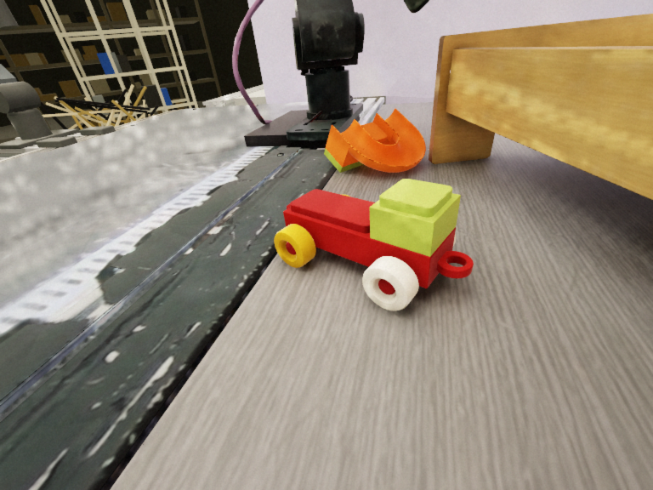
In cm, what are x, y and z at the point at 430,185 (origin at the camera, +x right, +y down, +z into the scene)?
(5.0, -2.9, 14.6)

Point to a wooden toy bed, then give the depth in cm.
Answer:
(593, 111), 13.9 cm

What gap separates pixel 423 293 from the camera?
159mm

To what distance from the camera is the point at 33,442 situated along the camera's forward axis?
11.0 cm

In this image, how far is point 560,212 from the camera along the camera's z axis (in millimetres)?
214

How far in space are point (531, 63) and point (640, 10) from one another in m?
0.64

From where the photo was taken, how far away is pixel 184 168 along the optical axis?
0.37m

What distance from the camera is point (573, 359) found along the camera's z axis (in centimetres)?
12.0

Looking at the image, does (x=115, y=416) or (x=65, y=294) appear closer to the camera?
(x=115, y=416)

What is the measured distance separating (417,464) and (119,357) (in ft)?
0.43

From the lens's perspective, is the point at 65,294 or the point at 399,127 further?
the point at 399,127

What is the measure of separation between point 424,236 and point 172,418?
125mm

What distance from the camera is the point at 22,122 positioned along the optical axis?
0.61 m

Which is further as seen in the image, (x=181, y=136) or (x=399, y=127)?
(x=181, y=136)

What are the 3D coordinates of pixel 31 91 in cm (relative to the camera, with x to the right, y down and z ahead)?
(-59.9, -31.2, 61.6)

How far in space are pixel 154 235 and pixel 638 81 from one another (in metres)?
0.28

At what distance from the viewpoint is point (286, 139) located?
406mm

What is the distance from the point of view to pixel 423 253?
0.14 metres
